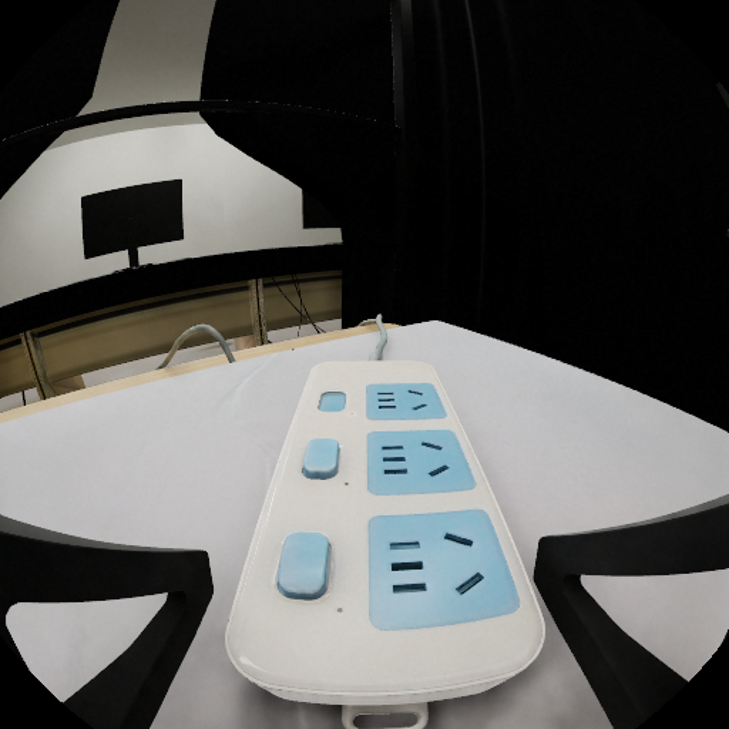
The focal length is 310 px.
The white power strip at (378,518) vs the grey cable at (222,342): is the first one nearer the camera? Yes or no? Yes
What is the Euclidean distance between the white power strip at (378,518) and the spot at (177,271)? Looks like 1395mm.
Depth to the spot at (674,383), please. I'd say 612mm.
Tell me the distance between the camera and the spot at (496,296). Around 1115mm.
